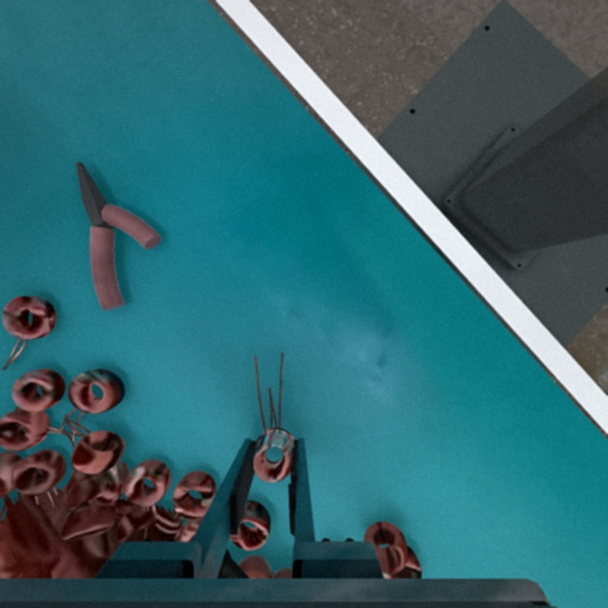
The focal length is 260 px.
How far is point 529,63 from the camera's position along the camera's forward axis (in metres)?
0.47

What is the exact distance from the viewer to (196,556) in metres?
0.08

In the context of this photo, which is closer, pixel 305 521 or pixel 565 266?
pixel 305 521

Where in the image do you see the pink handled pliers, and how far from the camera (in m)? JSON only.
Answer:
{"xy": [104, 233], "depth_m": 0.167}

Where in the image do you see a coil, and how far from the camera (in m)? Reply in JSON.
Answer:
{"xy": [265, 467], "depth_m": 0.161}

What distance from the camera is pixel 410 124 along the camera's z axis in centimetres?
47.5

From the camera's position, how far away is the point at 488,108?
1.558 ft

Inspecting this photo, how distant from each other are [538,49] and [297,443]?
76.1 cm

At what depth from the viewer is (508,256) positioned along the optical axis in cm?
46.5

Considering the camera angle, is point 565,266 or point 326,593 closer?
point 326,593

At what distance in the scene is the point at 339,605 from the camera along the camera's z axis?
65 mm

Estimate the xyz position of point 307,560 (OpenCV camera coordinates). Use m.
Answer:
(0.001, 0.078, 0.080)

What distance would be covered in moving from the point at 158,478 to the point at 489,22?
0.81 metres

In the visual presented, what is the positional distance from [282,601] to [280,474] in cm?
9.8

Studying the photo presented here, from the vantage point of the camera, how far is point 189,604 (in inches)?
2.58

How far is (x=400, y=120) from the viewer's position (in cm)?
47.5

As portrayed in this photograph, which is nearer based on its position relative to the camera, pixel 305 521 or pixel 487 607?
pixel 487 607

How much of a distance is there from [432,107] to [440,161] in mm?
99

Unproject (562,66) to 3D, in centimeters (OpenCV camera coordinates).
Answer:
(46.9, -43.1, 47.5)
